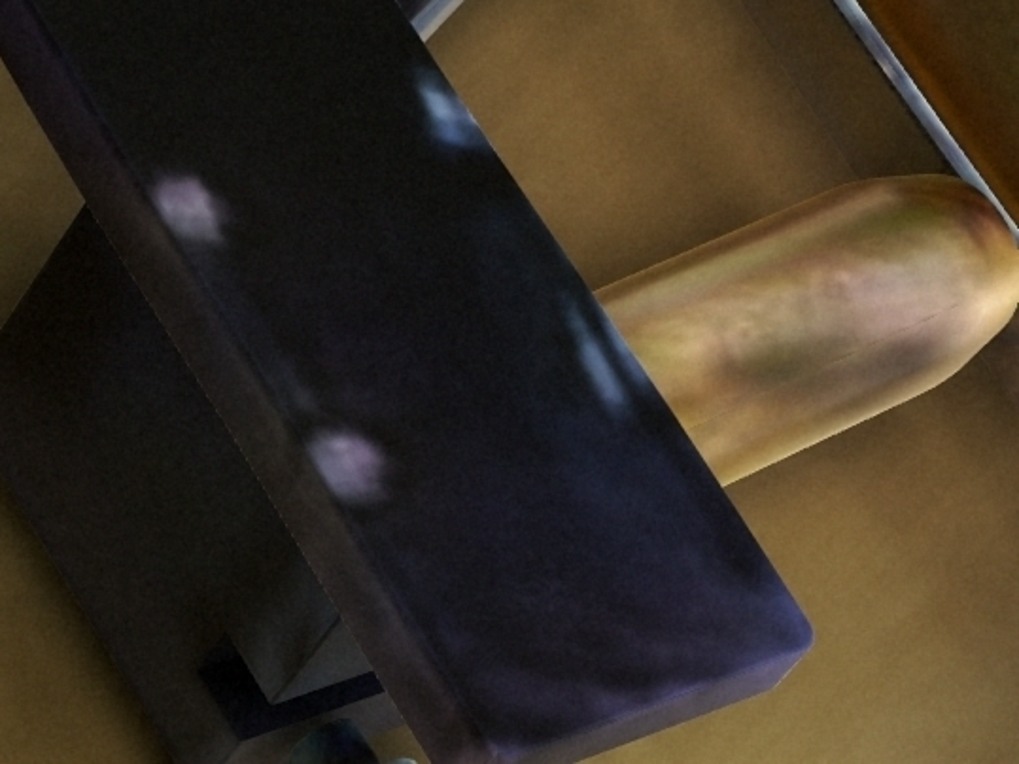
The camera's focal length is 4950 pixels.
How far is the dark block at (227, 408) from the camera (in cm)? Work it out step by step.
True size: about 6.2 cm
Opposite edges: (36, 532), (534, 210)
Size in pixels = sqrt((534 - 36)^2 + (532 - 210)^2) = 593 px
Depth = focal length * true size / size in pixels = 4950 * 6.2 / 593 = 51.8 cm
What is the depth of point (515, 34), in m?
0.602
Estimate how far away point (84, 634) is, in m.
0.518
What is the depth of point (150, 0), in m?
0.511
